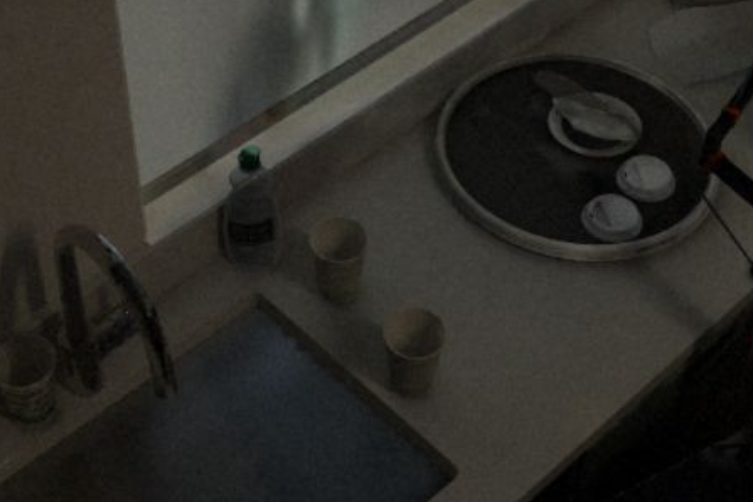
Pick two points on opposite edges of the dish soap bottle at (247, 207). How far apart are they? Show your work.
Physical size ~ 7.7 cm
Edge pixels: (225, 207), (277, 207)
Size in pixels = 277 - 225 = 52 px
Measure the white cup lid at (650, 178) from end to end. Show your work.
Physical size ~ 9.0 cm
Edge pixels: (616, 178), (675, 178)
Size in pixels = 675 - 616 = 59 px
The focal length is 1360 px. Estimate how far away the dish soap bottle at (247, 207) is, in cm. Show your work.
Distance = focal length * physical size / size in pixels = 1360 * 7.7 / 52 = 201.4 cm
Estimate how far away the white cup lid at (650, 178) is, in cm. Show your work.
Distance = focal length * physical size / size in pixels = 1360 * 9.0 / 59 = 207.5 cm
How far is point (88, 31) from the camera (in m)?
1.66
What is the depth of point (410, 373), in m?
1.84
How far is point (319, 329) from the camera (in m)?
1.99
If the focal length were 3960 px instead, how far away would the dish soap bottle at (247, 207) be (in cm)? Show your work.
Distance = focal length * physical size / size in pixels = 3960 * 7.7 / 52 = 586.4 cm
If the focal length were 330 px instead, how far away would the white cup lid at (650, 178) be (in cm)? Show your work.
Distance = focal length * physical size / size in pixels = 330 * 9.0 / 59 = 50.3 cm
